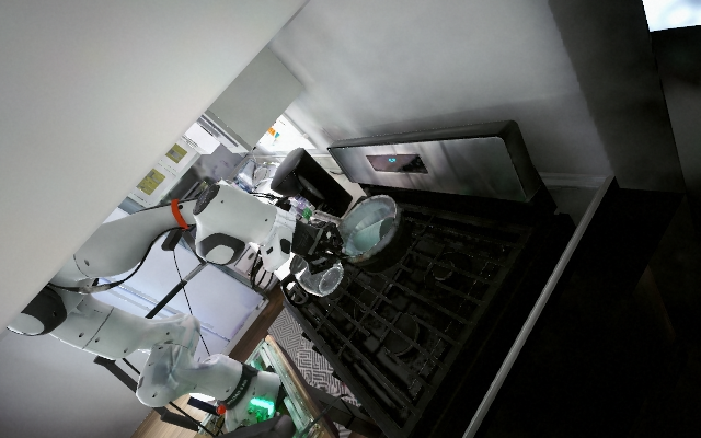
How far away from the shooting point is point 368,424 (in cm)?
120.9

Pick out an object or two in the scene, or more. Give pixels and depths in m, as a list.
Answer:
- black coffee maker (313, 179): 1.323 m
- stove grate (313, 332): 0.996 m
- glass coffee carafe (330, 281): 1.024 m

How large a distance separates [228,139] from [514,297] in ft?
3.38

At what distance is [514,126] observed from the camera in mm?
595

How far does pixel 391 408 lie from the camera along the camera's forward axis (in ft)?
2.32

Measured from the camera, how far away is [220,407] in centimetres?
93.0

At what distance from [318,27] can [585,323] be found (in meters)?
0.90

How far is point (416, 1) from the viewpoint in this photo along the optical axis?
0.60 meters

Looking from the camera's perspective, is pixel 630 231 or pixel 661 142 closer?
pixel 661 142

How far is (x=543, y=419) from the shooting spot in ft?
1.71

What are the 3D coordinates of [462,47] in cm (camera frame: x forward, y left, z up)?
(62.2, -21.8, 33.2)

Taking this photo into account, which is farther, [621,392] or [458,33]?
[621,392]

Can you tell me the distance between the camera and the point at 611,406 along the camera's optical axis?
86.5 centimetres

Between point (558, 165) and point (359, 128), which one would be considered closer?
point (558, 165)

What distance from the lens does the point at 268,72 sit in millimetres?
1145

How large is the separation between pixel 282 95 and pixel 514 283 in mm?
976

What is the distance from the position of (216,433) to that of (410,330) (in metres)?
0.87

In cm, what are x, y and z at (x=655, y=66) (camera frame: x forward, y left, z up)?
(44.8, -42.6, 21.3)
